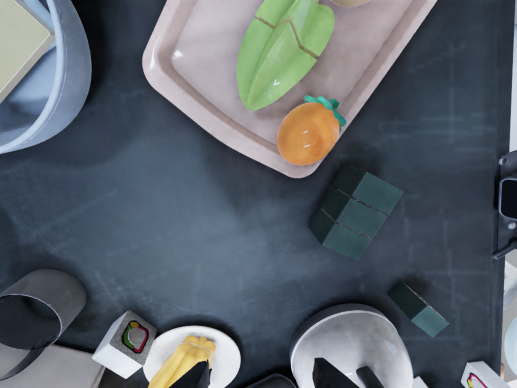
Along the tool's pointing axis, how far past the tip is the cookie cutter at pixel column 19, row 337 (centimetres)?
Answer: 6.7
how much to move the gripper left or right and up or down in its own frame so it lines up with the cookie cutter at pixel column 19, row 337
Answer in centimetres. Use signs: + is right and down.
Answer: [-20.3, +3.0]
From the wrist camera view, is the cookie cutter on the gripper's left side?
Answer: Yes
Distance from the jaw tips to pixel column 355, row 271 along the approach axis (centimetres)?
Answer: 11.3
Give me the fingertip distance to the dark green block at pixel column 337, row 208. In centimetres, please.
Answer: 11.7
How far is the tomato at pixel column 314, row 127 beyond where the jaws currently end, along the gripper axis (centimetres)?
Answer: 3.1
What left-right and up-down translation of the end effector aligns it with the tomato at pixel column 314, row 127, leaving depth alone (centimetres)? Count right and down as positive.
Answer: [+3.4, -13.6]
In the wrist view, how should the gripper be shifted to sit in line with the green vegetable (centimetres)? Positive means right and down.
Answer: [+1.5, -18.5]
